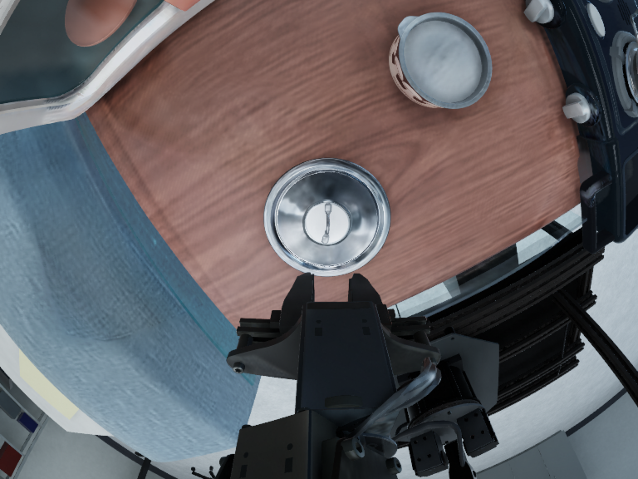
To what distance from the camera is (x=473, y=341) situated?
30.1cm

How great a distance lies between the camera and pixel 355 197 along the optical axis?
0.689 feet

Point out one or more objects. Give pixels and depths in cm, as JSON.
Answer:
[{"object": "stove knob", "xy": [580, 108], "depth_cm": 14.5}, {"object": "round container", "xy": [432, 41], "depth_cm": 14.2}, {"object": "silver lid", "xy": [350, 215], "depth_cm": 21.4}]

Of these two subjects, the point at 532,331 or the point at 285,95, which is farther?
the point at 532,331

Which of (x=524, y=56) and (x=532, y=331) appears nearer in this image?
(x=524, y=56)

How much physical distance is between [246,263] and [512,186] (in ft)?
0.804

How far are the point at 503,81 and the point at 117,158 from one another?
33.2 cm

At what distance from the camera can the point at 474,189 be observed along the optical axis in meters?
0.209

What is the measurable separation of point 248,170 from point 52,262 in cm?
21.4

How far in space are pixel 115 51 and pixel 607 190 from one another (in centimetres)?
44.1

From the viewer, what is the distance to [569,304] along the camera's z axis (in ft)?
0.999

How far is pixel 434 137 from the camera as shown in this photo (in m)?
0.192

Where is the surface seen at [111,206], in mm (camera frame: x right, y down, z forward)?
(-245, -39, 271)

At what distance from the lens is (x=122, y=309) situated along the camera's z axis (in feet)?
0.790

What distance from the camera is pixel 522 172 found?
200 mm

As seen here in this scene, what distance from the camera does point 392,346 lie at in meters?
0.113

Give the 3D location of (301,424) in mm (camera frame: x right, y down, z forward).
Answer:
(-5, 47, 61)
